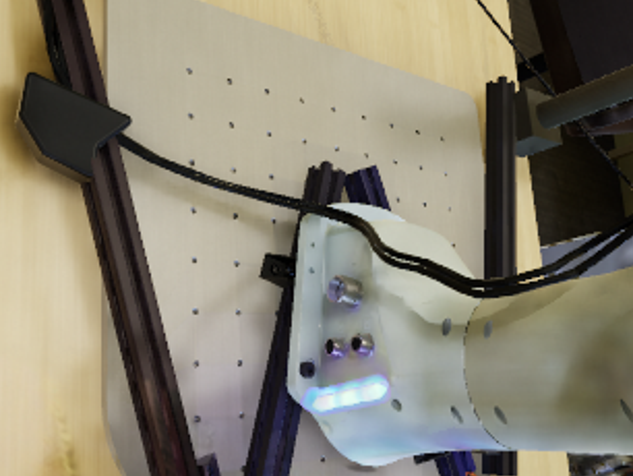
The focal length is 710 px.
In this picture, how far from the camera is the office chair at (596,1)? 150.4 centimeters.
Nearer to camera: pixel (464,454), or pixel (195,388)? Pixel (195,388).
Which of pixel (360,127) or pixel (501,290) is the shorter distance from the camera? Pixel (501,290).
